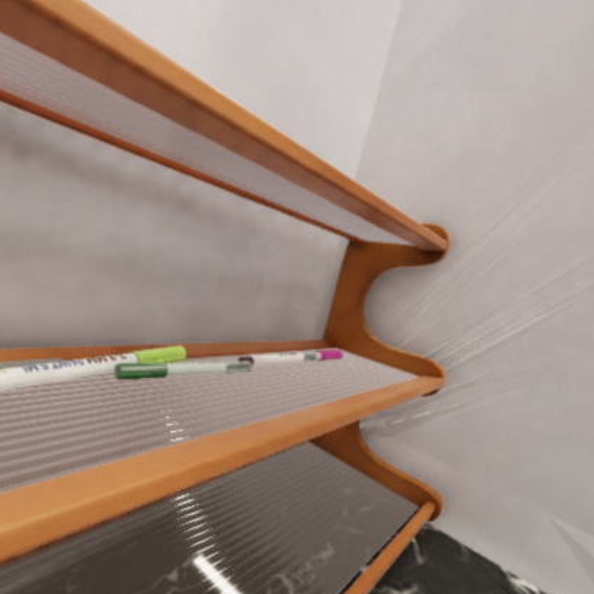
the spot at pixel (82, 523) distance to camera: 7.8 cm
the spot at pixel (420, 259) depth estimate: 41.0 cm
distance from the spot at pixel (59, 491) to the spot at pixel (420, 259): 39.0 cm
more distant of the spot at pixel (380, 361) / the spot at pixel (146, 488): The spot at pixel (380, 361)
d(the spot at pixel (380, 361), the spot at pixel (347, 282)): 10.3 cm
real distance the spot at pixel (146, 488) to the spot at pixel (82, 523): 2.1 cm
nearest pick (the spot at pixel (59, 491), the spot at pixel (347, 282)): The spot at pixel (59, 491)
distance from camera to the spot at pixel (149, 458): 11.2 cm
